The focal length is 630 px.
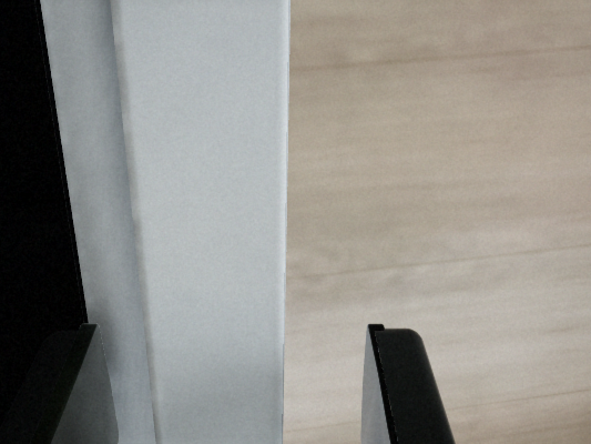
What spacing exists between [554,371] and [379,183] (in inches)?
11.54

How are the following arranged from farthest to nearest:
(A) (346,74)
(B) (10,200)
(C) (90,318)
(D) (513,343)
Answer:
(D) (513,343), (A) (346,74), (B) (10,200), (C) (90,318)

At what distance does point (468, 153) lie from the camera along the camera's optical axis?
0.50 meters

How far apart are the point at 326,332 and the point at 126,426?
0.47m

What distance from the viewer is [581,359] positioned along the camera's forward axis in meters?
0.63

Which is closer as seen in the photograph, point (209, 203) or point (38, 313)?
point (209, 203)

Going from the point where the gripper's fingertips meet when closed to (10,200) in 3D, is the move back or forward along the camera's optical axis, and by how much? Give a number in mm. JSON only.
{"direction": "forward", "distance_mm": 191}

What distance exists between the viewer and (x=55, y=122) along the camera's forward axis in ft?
0.25

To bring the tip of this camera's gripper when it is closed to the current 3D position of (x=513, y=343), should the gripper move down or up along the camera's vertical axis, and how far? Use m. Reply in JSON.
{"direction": "down", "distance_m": 0.094}

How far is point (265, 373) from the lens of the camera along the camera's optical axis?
74mm

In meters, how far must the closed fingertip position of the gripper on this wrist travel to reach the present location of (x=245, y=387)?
0.01

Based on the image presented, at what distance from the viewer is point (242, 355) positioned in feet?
0.24

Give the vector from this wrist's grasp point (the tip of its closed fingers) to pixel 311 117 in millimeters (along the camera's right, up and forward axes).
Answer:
(20, 100, 376)

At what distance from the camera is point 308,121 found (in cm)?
46.5

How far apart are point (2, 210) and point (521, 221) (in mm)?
418

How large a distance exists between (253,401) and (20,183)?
23.6 centimetres

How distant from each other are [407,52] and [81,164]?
1.337 feet

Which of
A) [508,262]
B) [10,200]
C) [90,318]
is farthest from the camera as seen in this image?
[508,262]

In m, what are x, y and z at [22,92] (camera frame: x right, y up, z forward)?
(-0.115, 0.054, 0.260)

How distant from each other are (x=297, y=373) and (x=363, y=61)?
0.942 feet

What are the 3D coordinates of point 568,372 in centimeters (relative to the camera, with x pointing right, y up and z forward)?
(27.2, -15.0, 63.7)

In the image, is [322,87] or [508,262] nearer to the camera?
[322,87]

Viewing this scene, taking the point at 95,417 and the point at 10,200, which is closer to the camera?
the point at 95,417

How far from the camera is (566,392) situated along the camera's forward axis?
650 millimetres

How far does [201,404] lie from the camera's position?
0.243 ft

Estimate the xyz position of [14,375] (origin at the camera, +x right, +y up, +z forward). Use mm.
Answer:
(-80, -44, 177)

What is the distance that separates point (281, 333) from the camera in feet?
0.24
